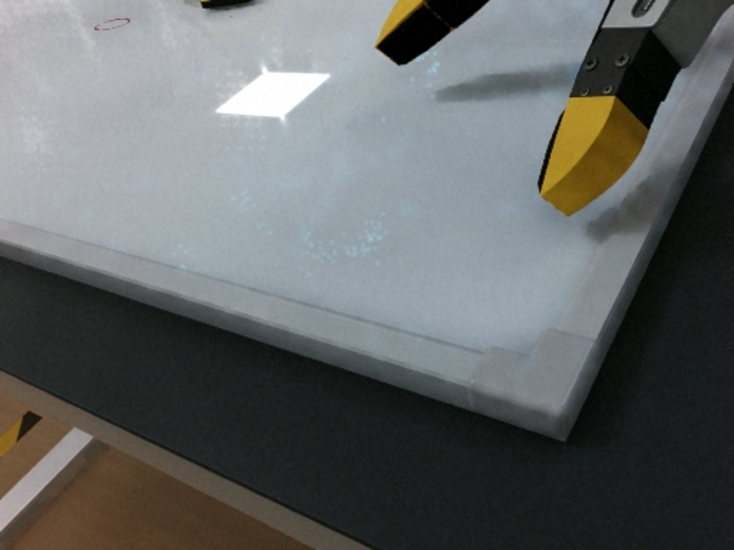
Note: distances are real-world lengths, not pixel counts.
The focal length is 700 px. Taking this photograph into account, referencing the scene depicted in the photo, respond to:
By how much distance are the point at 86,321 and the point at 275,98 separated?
0.190 metres

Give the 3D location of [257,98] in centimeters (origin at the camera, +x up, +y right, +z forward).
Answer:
(11.1, -6.9, 43.8)

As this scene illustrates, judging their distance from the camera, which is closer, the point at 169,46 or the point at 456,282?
the point at 456,282

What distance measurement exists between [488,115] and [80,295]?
21.8 cm

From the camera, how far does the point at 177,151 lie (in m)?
0.404

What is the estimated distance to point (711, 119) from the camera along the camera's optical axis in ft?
1.027

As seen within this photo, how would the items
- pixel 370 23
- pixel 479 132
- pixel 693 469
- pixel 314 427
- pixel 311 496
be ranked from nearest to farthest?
pixel 693 469 < pixel 311 496 < pixel 314 427 < pixel 479 132 < pixel 370 23

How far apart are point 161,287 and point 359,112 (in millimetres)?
159

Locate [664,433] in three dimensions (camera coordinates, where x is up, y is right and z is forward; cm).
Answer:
(-4.6, 8.7, 20.5)

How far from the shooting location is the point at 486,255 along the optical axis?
0.270m

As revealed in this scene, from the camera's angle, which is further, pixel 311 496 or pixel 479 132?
pixel 479 132

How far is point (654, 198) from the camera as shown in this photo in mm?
267

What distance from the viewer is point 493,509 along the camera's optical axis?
0.198m

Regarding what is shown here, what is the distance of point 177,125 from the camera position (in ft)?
1.420

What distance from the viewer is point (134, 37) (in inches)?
23.46

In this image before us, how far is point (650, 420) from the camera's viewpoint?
20.9 cm

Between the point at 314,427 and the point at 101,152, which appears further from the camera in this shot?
the point at 101,152

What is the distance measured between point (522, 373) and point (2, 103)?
19.22 inches

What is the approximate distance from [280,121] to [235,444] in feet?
0.731

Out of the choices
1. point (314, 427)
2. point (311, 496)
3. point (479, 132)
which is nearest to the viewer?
point (311, 496)

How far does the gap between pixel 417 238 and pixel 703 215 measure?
112mm

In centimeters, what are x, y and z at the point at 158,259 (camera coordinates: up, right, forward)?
(0.7, -9.5, 31.9)

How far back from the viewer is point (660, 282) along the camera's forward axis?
25.2cm
